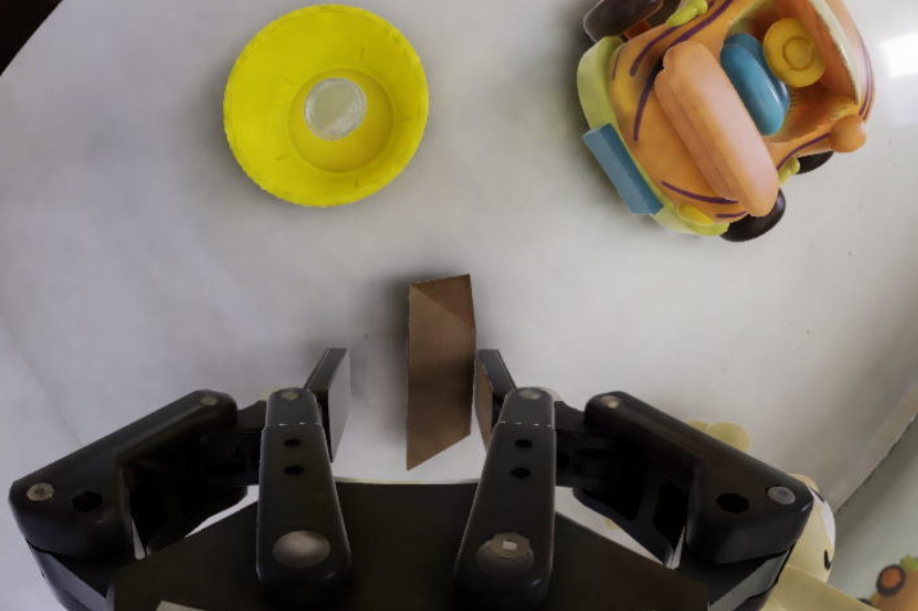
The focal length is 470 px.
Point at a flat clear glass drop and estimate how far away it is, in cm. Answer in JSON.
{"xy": [342, 113], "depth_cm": 14.0}
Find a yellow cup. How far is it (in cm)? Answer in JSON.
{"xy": [367, 168], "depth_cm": 15.6}
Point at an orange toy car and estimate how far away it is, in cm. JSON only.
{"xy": [699, 160], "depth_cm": 10.9}
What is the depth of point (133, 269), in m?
0.162
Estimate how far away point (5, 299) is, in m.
0.164
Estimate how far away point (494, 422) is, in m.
0.113
